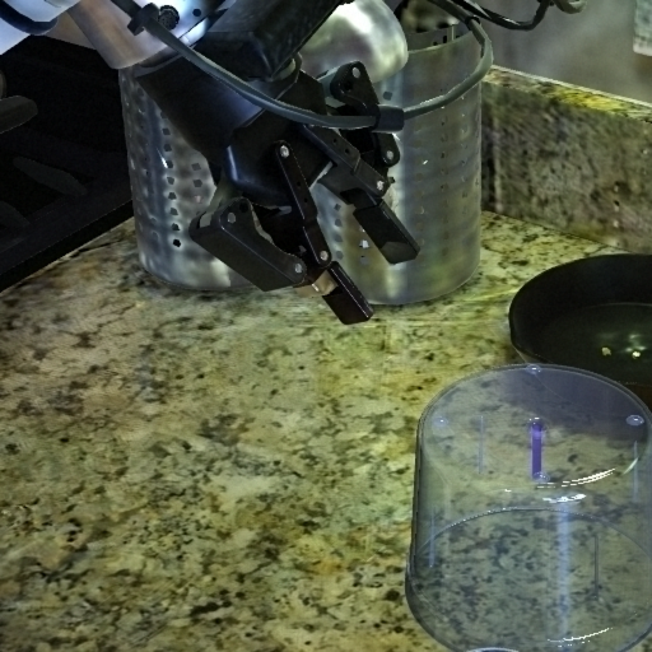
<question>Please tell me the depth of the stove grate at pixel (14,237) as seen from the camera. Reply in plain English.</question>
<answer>From the viewpoint of this photo, the stove grate at pixel (14,237) is 1.290 m away.</answer>
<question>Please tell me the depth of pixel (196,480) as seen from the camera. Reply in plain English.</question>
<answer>From the viewpoint of this photo, pixel (196,480) is 1.071 m away.</answer>
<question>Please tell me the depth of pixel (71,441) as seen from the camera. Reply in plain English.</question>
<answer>From the viewpoint of this photo, pixel (71,441) is 1.112 m away.</answer>
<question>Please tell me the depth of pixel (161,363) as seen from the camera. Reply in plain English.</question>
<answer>From the viewpoint of this photo, pixel (161,363) is 1.183 m away.</answer>
